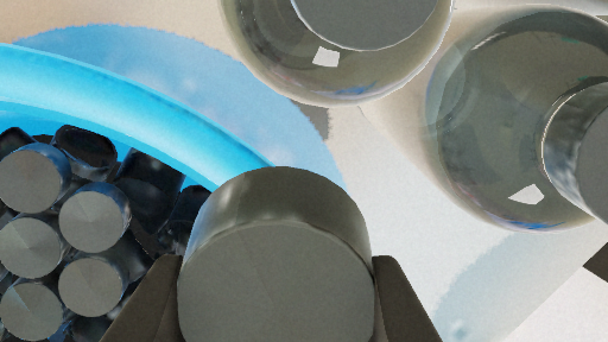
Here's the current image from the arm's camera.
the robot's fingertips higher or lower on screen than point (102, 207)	lower
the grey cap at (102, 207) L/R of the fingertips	left
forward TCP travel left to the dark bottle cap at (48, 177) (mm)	151
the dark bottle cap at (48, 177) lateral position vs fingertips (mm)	104 to the left
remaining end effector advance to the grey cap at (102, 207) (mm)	145
